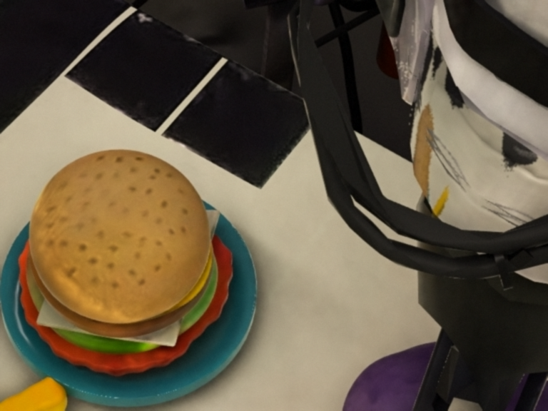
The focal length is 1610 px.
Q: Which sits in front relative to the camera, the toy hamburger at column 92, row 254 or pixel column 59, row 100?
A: Between the toy hamburger at column 92, row 254 and pixel column 59, row 100, the one closer to the camera is the toy hamburger at column 92, row 254.
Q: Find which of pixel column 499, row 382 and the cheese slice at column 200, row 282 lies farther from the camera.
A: Comparing how far pixel column 499, row 382 and the cheese slice at column 200, row 282 are from the camera, the farther is the cheese slice at column 200, row 282.
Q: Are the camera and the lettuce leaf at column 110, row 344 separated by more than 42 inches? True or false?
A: false
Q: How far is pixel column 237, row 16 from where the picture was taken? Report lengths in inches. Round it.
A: Looking through the camera, pixel column 237, row 16 is about 69 inches away.
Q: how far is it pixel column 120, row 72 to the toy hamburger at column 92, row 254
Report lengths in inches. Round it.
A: The segment joining pixel column 120, row 72 and the toy hamburger at column 92, row 254 has a length of 6 inches.
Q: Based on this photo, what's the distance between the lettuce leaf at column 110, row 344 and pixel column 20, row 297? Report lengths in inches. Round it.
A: Measured point to point, the lettuce leaf at column 110, row 344 and pixel column 20, row 297 are 2 inches apart.
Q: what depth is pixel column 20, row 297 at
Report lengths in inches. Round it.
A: The distance from the camera to pixel column 20, row 297 is 24 inches.
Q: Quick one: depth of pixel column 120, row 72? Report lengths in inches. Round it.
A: The photo places pixel column 120, row 72 at a depth of 27 inches.
